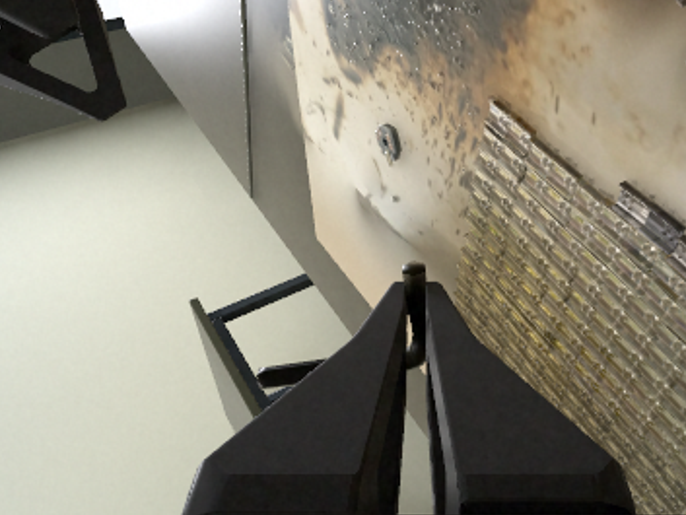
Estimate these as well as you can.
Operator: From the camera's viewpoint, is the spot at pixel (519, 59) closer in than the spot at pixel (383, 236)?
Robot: yes
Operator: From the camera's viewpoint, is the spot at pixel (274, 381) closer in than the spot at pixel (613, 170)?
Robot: yes
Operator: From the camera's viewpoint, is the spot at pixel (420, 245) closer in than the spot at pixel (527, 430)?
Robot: no
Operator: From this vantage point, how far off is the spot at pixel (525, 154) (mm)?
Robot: The spot at pixel (525, 154) sits about 287 millimeters away.
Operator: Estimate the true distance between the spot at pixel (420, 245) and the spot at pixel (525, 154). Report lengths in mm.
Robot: The distance is about 150 millimeters.
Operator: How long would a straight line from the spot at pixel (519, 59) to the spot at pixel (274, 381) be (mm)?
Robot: About 185 millimeters, straight-line.
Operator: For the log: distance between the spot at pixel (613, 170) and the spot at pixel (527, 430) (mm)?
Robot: Roughly 195 millimeters in a straight line.
